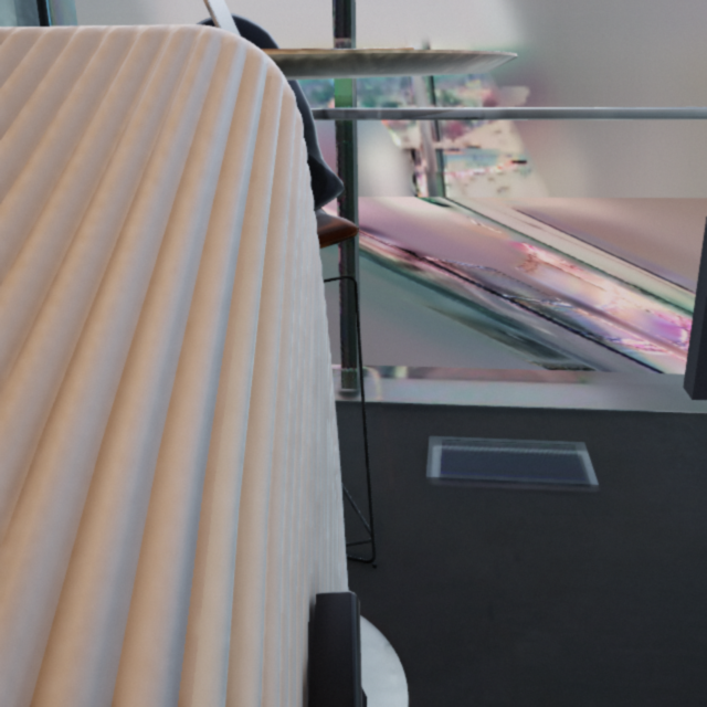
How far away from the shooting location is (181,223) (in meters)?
0.11

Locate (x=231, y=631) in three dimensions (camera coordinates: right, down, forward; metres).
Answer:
(-0.012, 0.028, 0.079)

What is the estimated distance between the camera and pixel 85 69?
13.7 cm

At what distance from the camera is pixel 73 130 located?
0.405 feet

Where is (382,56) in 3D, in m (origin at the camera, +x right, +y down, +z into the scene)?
(0.026, -0.265, 0.706)

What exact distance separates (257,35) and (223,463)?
1606mm

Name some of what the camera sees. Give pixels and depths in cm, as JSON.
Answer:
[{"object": "round table", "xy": [483, 61], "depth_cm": 83.7}]

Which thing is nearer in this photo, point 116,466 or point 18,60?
point 116,466

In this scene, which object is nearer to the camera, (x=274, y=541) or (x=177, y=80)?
(x=274, y=541)

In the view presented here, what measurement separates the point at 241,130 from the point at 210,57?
0.072 ft

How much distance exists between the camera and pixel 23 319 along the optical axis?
9.2 cm

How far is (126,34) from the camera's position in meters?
0.15

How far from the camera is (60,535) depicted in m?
0.07

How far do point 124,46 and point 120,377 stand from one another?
0.280 feet

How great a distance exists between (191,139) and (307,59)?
0.59 meters

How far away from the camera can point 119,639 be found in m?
0.07

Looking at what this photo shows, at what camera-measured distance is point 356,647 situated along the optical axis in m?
0.11
